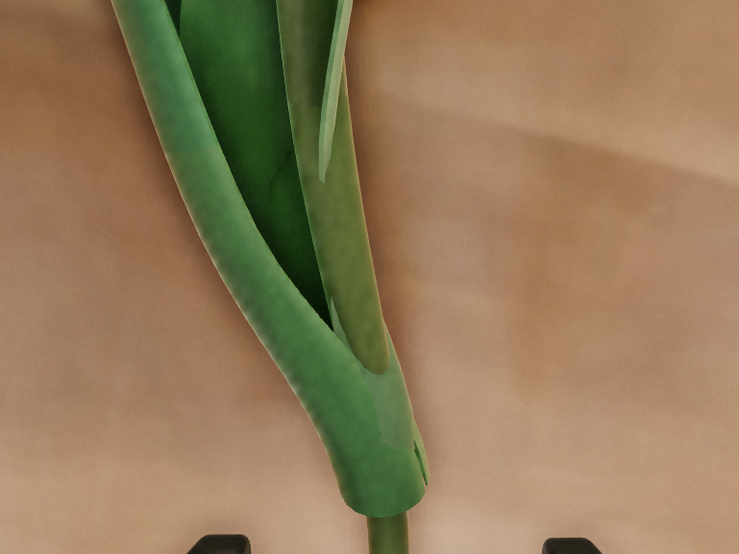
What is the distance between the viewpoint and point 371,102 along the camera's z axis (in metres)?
0.090

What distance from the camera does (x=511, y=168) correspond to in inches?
3.65

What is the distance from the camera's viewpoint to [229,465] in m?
0.113

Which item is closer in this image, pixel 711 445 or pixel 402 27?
pixel 402 27

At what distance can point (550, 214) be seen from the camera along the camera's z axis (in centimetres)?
9.5

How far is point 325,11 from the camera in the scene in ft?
0.223

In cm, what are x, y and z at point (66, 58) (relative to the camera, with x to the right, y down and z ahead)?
(-2.4, -1.7, 8.8)

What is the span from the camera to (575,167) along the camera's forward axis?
9.2 centimetres

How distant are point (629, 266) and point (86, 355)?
5.1cm

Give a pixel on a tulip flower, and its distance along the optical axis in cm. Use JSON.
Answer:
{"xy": [239, 8], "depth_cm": 7.3}

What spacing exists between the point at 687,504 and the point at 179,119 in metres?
0.071

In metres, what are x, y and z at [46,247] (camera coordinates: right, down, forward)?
(-0.028, -0.003, 0.098)

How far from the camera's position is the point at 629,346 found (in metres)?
0.103

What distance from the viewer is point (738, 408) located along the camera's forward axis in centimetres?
10.7

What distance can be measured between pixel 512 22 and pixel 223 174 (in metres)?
0.027

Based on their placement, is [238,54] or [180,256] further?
[180,256]

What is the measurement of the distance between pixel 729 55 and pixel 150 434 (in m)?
0.064
